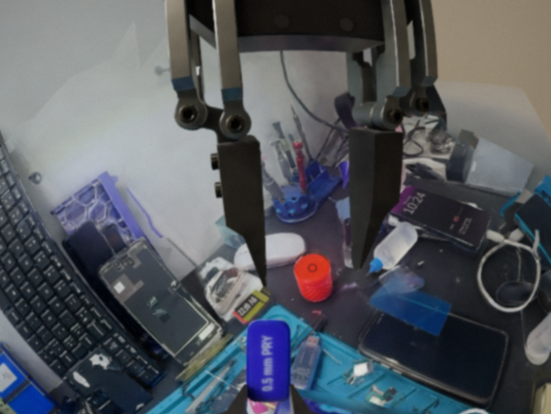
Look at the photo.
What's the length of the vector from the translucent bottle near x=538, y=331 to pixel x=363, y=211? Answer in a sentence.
The distance is about 246 mm.

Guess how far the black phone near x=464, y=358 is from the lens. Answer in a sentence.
It's roughly 172 mm from the lens.

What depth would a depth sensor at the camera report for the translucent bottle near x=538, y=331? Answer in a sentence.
It's 135 mm away.

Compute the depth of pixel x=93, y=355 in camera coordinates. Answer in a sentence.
The camera is 211 mm from pixel x=93, y=355.

